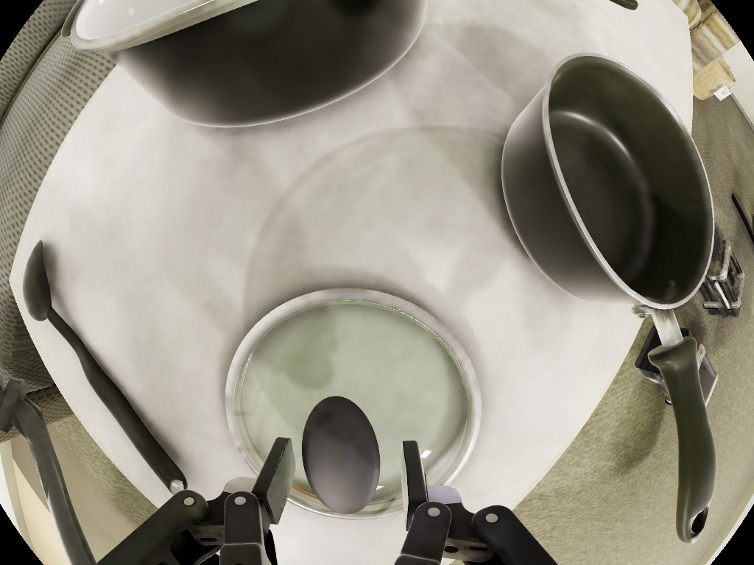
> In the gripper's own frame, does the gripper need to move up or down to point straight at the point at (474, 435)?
down
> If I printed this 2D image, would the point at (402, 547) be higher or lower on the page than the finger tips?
Lower
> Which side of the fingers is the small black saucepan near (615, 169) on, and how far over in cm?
right 19.7
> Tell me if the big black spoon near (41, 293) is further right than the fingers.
No
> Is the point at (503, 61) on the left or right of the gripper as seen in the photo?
right
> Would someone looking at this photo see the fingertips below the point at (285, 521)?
No
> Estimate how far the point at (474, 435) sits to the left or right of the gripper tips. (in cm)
right 7.1
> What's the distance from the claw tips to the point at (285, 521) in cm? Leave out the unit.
11.5
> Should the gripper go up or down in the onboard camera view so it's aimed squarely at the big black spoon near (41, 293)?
up
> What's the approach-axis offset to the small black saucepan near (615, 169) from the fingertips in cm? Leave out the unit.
7.1
